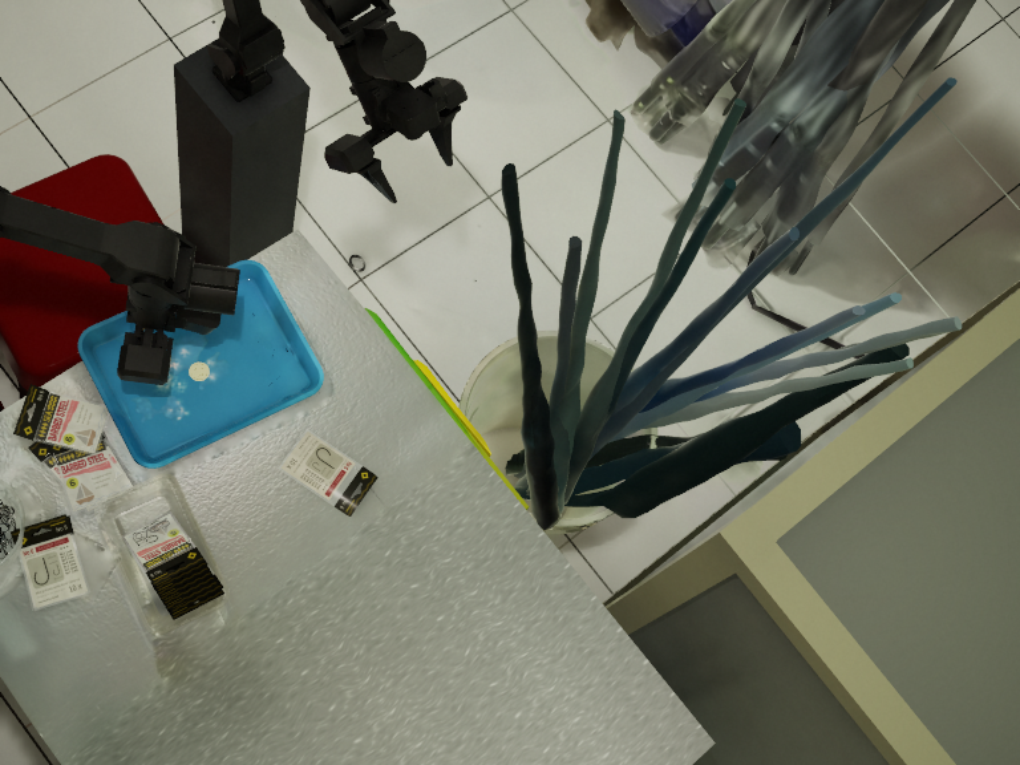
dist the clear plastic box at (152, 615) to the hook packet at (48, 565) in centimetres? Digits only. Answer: 15
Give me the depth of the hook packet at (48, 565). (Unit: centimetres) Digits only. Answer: 182
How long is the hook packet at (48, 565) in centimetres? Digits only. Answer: 10
